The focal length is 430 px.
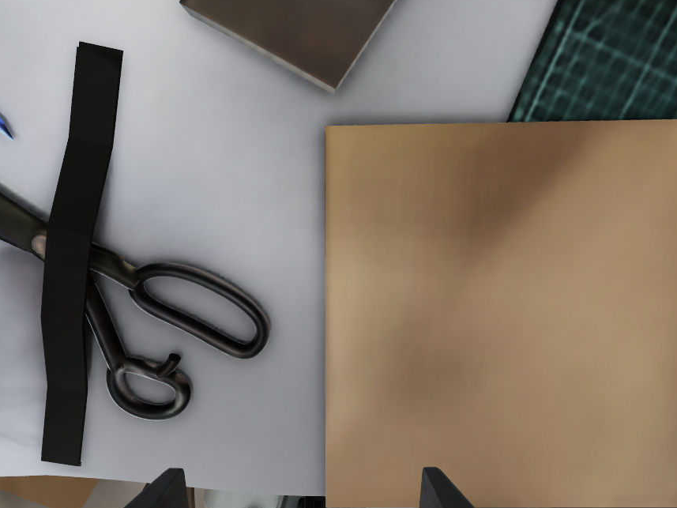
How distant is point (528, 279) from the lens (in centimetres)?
26.4

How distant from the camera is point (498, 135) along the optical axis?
24.3 cm

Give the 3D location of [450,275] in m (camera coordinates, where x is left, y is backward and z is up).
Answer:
(-0.067, -0.262, -0.013)

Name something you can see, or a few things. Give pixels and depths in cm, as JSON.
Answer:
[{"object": "black strip", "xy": [89, 117], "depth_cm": 23.8}, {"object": "dark brown block", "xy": [326, 31], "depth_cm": 21.6}, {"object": "black scissors", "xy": [133, 276], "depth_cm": 25.1}]

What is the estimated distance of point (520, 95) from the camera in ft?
0.799

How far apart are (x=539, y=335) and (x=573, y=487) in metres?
0.116

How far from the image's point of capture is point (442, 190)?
0.819 feet

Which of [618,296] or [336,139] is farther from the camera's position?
[618,296]

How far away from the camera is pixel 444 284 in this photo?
0.862ft

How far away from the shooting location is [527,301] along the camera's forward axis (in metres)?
0.267

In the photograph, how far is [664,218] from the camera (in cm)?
25.8

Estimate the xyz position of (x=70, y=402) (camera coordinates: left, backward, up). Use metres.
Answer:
(0.172, -0.274, -0.095)

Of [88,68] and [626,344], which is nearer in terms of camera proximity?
[88,68]

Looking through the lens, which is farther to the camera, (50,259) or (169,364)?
(169,364)

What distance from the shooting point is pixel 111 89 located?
23.5cm

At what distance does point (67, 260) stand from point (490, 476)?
0.300 metres

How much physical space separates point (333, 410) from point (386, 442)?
4.2cm

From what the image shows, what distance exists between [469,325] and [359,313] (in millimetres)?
69
